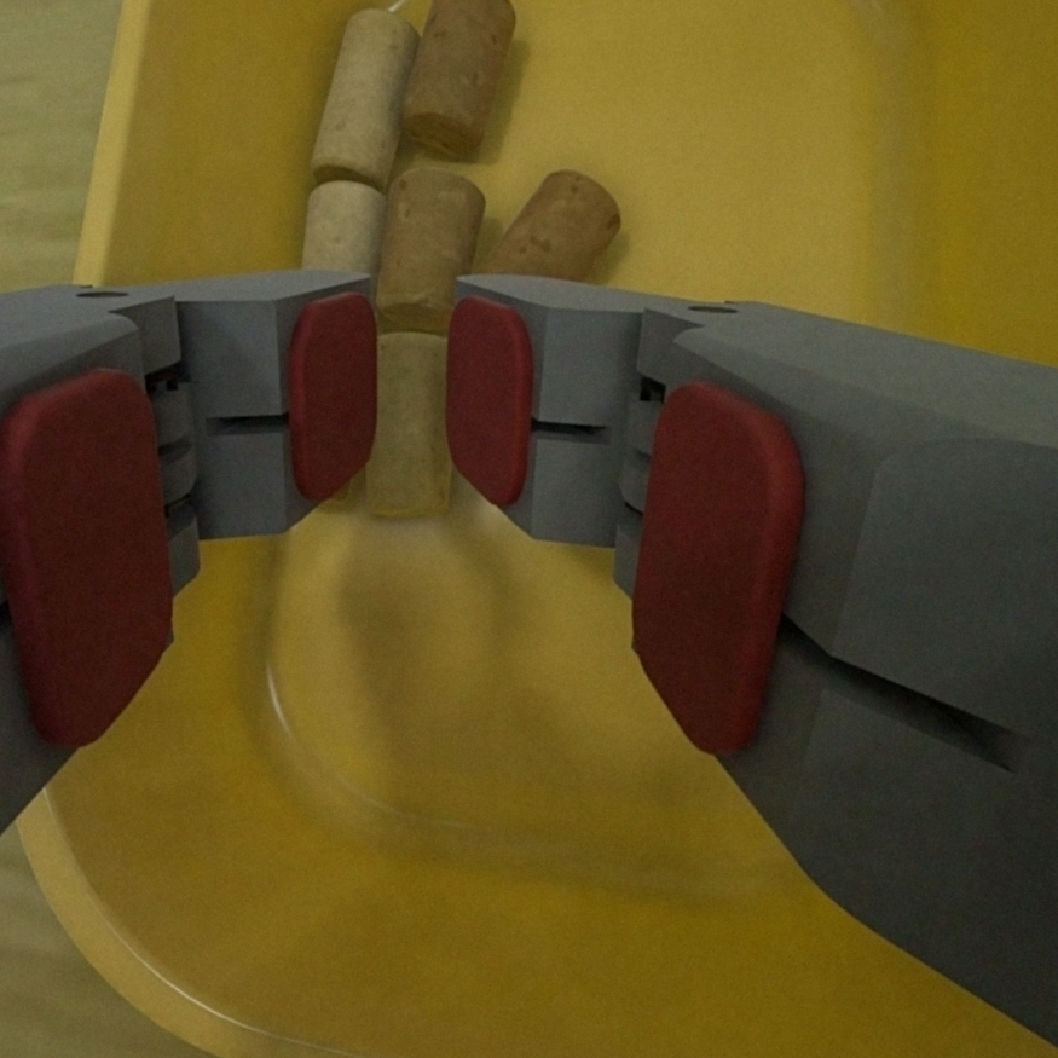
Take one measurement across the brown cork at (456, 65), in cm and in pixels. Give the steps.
Physical size ≈ 2.0 cm
Opposite edges: (417, 54), (500, 77)
Size in the image = √((500 − 417)² + (77 − 54)²) = 86 px
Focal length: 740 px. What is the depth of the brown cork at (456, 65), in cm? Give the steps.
Depth = focal length × physical size ÷ size in the image = 740 × 2.0 ÷ 86 = 17.2 cm
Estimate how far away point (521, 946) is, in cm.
12.5
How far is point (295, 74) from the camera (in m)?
0.182
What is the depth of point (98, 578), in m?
0.062
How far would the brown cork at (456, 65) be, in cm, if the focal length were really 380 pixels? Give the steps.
Depth = focal length × physical size ÷ size in the image = 380 × 2.0 ÷ 86 = 8.8 cm
